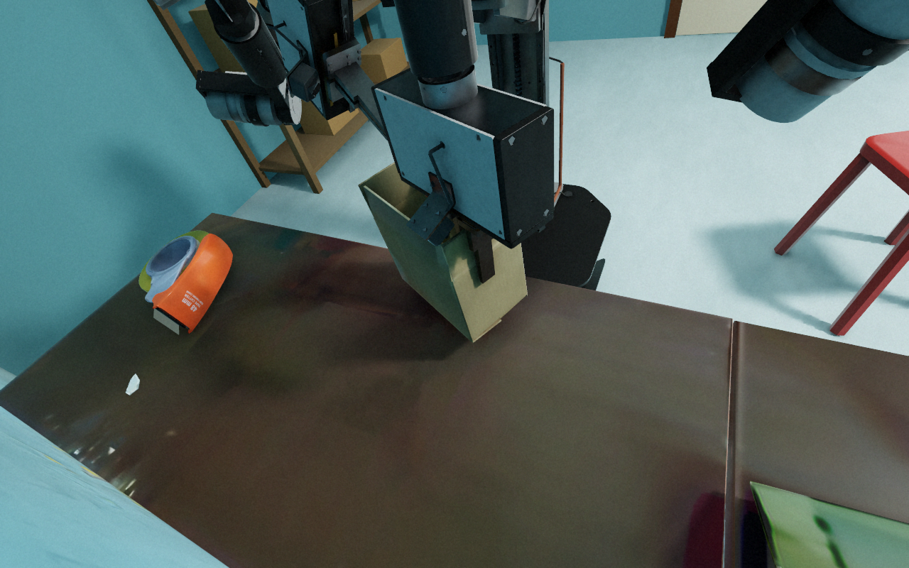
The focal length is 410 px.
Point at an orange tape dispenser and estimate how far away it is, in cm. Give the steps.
Location: (202, 265)
Endpoints: (155, 318), (212, 233)
Apparent size = √((212 - 155)² + (318 - 233)²) = 102 px
Real size ≈ 14.8 cm
Depth = focal length · real size / apparent size = 410 · 14.8 / 102 = 59.5 cm
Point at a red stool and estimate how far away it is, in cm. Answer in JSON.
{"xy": [888, 153], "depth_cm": 103.0}
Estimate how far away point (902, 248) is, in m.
1.005
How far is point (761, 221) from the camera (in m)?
1.549
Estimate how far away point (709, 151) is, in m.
1.883
